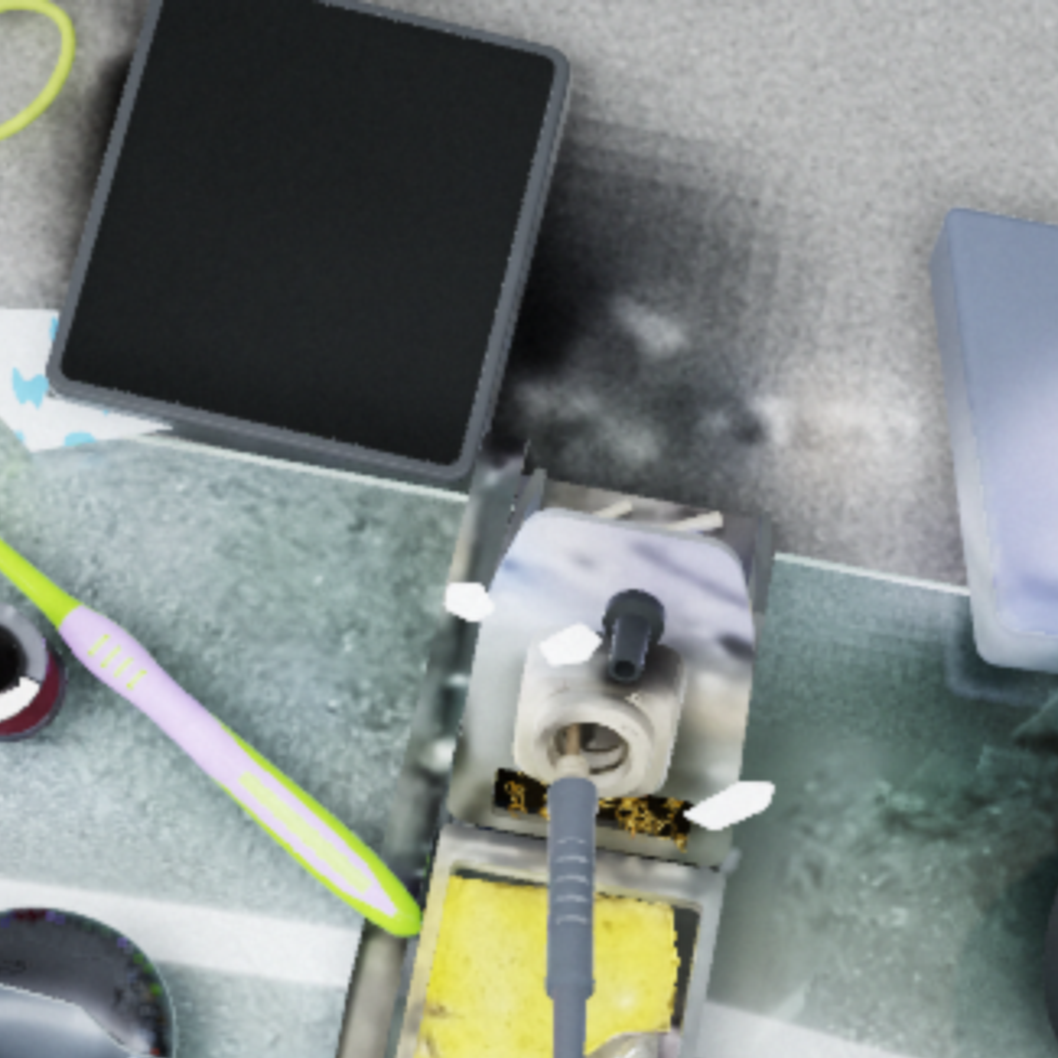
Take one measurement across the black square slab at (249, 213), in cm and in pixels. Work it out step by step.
True size ≈ 11.4 cm
Edges: (98, 177), (526, 281)
Size in the image = √((526 - 98)² + (281 - 177)²) = 440 px
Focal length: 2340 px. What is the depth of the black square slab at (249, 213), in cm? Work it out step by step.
Distance from the camera = focal length × true size / size in the image = 2340 × 11.4 / 440 = 60.6 cm
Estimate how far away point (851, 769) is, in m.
0.614
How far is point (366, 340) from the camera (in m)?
0.607
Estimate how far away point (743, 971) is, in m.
0.602
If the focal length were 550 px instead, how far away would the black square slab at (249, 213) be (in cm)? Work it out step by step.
Distance from the camera = focal length × true size / size in the image = 550 × 11.4 / 440 = 14.2 cm
